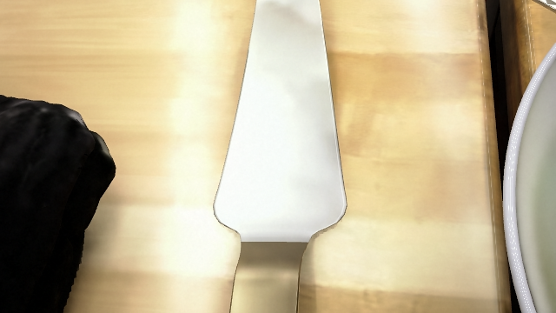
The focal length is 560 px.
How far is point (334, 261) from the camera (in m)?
0.197
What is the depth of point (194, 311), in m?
0.195
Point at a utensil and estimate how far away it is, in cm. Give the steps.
Location: (271, 138)
Edges: (225, 156), (340, 156)
Size in pixels = 340 - 225 = 115 px
True size ≈ 4.6 cm
Depth = focal length · true size / size in pixels = 560 · 4.6 / 115 = 22.4 cm
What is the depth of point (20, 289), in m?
0.163
